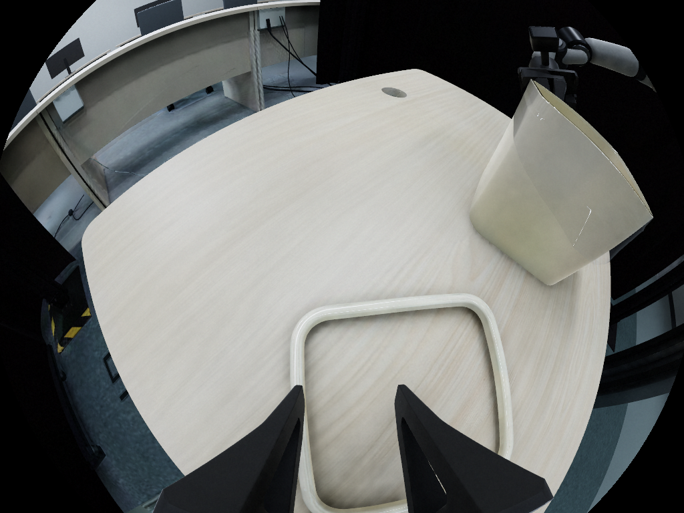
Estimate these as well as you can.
**Question:** Estimate depth: the white ring at (405, 305). Measure in centimeters. Round it. Say it as you would aloud.
**Answer:** Seventeen centimetres.

**Question:** depth from camera for the translucent container at (561, 143)
Measure in centimeters. Round it. Say it as you would aloud.
**Answer:** Eleven centimetres.

**Question:** Is the point at (267, 288) more than 40 centimetres from where the picture was taken? (Y/N)
**Answer:** N.

**Question:** For the log: distance between the white ring at (405, 305) and the translucent container at (561, 143) in centimeters? Round it. Say it as you would aloud.
**Answer:** Seventeen centimetres.

**Question:** Depth check: is the point at (239, 254) in front of the point at (290, 454) from the camera's point of view? (Y/N)
**Answer:** N.

**Question:** Compared with the point at (457, 153), is the point at (339, 421) farther from the camera? (Y/N)
**Answer:** N.

**Question:** Can you tell how far the point at (310, 293) is from the camera in centimeters? Round it. Say it as you would aloud.
**Answer:** Eighteen centimetres.

**Question:** What depth would a depth sensor at the camera report for the point at (192, 411) in centimeters? Round it. Say it as you would aloud.
**Answer:** Thirteen centimetres.

